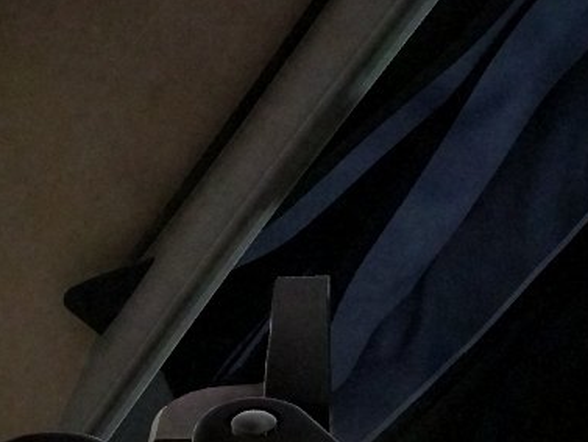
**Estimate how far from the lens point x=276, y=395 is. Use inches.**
5.1

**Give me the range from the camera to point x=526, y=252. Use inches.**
12.6

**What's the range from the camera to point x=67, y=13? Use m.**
0.356

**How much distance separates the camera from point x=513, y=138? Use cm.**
32.2

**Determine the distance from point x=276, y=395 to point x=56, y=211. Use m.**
0.263

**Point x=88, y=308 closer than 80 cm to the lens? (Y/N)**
Y

